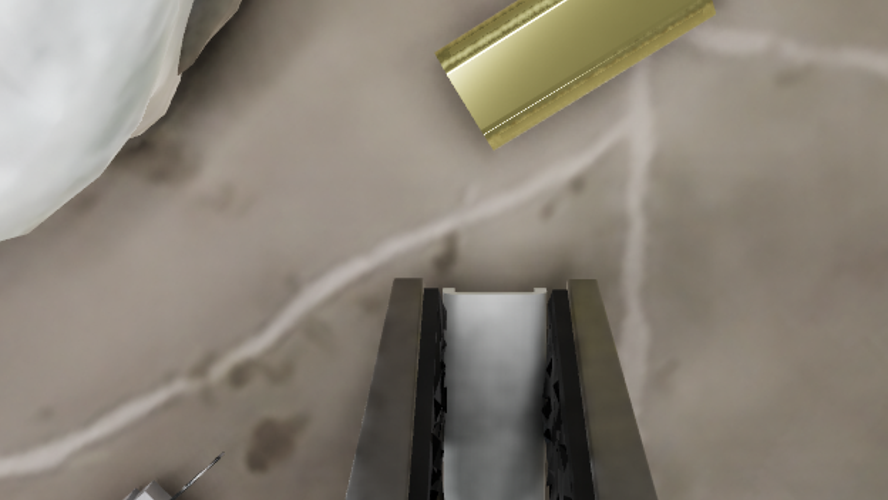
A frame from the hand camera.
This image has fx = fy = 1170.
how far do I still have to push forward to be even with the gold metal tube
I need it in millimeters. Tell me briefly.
27 mm along the approach axis.

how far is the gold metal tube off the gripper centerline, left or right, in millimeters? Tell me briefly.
Close to 23 mm right.

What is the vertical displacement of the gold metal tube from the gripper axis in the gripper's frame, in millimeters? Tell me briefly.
Looks like 40 mm up.

